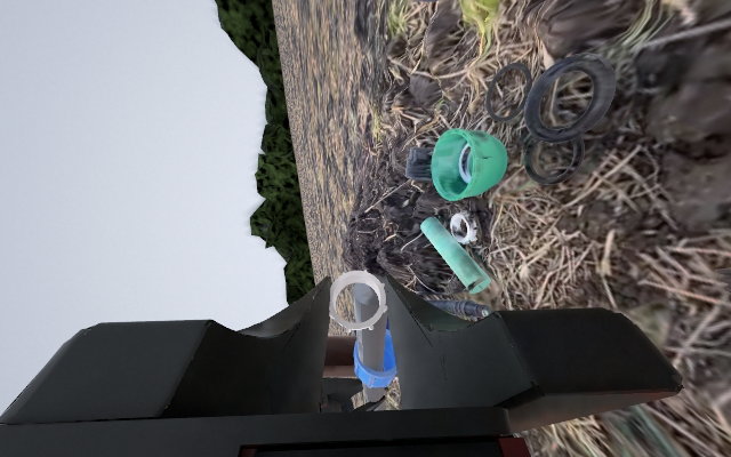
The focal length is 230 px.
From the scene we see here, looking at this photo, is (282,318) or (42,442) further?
(282,318)

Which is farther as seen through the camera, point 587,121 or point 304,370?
point 587,121

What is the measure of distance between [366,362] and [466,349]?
21.7 cm

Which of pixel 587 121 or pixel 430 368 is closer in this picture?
pixel 430 368

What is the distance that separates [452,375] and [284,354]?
43mm

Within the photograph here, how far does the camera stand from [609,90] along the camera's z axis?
13.5 centimetres

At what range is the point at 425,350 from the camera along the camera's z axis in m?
0.07

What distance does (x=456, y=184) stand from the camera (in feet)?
0.86

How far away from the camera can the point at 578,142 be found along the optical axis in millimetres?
160

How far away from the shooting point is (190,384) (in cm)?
3.0

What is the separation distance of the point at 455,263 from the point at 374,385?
0.16m

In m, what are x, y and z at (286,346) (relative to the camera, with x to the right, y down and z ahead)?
(-0.022, 0.033, 0.065)

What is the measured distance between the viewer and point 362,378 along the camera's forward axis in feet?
0.81

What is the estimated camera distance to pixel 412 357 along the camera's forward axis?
8.3 cm

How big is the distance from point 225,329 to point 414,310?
0.06m

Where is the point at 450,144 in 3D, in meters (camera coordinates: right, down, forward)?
(0.090, -0.089, 0.248)

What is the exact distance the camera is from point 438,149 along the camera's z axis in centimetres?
24.9

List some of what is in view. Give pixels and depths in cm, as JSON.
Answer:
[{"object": "dark seal ring", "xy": [605, 75], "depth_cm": 13.5}, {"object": "white grip ring", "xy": [371, 281], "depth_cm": 14.4}, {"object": "green nut", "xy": [487, 162], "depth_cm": 20.4}, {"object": "black threaded adaptor", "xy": [417, 163], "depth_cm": 27.3}]
